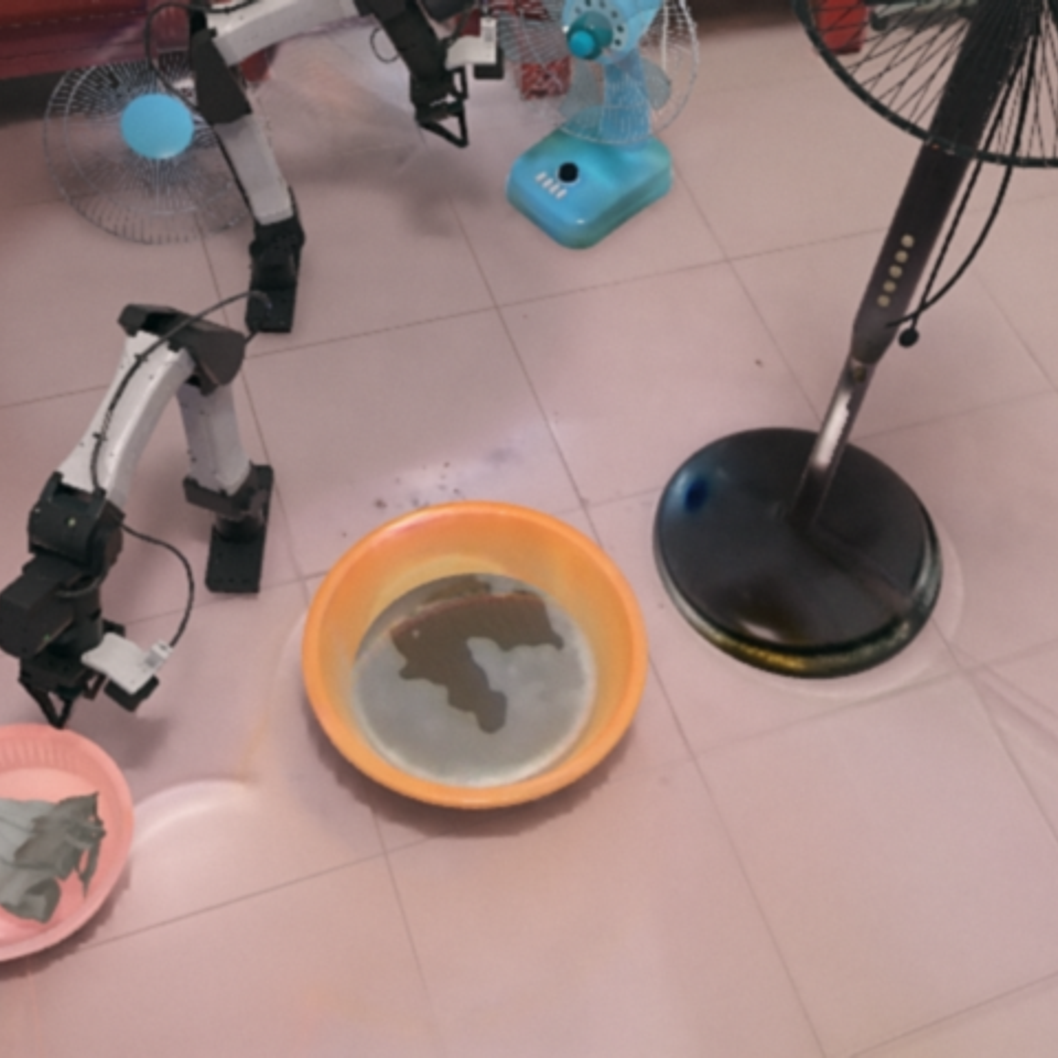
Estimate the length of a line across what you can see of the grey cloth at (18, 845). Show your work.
Physical size ≈ 13.0 cm
Edges: (18, 800), (18, 916)
Apparent size = 916 − 800 = 116 px
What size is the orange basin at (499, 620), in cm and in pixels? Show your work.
Physical size ≈ 41.5 cm
Edges: (301, 654), (648, 654)
Apparent size = 648 − 301 = 347 px
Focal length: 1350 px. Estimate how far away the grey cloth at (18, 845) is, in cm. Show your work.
Distance = focal length × physical size ÷ apparent size = 1350 × 13.0 ÷ 116 = 151.3 cm
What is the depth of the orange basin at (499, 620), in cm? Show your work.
Distance = focal length × physical size ÷ apparent size = 1350 × 41.5 ÷ 347 = 161.5 cm
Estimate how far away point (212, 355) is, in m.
1.451
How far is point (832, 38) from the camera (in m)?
2.532
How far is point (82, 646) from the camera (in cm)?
143.7
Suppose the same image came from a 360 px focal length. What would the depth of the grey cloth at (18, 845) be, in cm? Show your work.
Distance = focal length × physical size ÷ apparent size = 360 × 13.0 ÷ 116 = 40.3 cm
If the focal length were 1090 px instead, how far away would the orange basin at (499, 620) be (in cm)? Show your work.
Distance = focal length × physical size ÷ apparent size = 1090 × 41.5 ÷ 347 = 130.4 cm
